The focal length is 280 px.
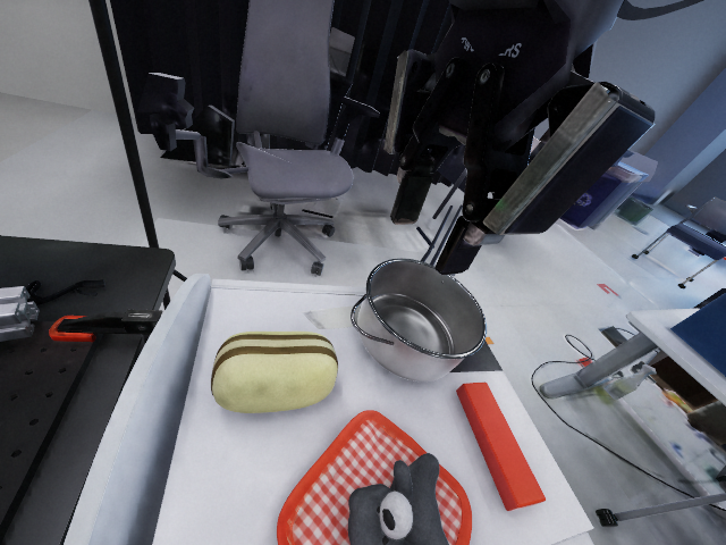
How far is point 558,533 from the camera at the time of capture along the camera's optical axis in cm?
20.9

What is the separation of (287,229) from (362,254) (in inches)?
19.21

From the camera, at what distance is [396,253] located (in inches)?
75.08

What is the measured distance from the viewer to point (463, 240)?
157 millimetres

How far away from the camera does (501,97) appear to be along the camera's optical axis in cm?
12.5

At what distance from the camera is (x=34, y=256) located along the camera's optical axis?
38.7 cm

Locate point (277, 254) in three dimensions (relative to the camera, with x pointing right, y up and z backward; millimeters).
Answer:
(-471, 97, -1555)

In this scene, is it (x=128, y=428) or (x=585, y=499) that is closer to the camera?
(x=128, y=428)

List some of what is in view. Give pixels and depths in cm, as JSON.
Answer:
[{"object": "red block", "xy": [491, 445], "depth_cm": 22.7}, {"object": "yellow plush", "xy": [247, 383], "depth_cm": 17.8}, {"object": "office chair", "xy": [277, 64], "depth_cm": 132.9}, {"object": "steel pot", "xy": [445, 323], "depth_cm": 33.1}]

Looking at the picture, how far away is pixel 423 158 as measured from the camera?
19.1 cm

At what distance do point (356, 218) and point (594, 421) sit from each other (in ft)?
5.817

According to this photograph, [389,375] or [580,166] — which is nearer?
[580,166]

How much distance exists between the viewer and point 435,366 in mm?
243

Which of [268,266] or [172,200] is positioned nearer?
[268,266]

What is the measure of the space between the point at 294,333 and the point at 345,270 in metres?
1.412

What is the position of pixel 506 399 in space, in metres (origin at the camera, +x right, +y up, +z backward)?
(0.144, -0.127, -0.283)

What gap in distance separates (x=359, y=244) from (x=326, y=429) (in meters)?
1.669

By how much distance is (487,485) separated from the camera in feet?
0.717
